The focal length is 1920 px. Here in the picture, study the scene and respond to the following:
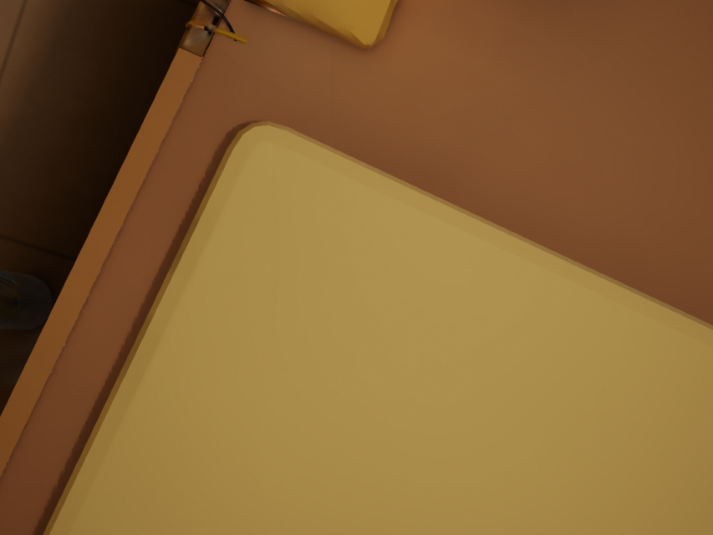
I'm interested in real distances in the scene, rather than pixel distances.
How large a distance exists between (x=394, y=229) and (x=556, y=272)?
0.180m

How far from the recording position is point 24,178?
9.170 ft

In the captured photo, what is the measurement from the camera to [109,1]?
9.227 ft

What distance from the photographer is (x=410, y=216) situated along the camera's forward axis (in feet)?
6.741

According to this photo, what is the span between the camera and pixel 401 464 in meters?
2.026

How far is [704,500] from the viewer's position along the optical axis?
2041mm

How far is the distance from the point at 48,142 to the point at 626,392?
109.8 cm

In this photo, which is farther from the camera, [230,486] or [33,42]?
[33,42]

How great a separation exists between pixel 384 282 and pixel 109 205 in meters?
0.314

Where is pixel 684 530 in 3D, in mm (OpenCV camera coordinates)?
(349, 280, 2037)

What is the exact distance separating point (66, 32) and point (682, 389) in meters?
1.180

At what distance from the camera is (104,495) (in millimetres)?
2005

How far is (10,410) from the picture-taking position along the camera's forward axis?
2064 millimetres

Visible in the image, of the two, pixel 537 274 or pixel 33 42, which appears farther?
pixel 33 42

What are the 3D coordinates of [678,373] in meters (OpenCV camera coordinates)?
(0.345, 0.113, 2.054)

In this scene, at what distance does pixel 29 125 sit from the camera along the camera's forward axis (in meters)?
2.799
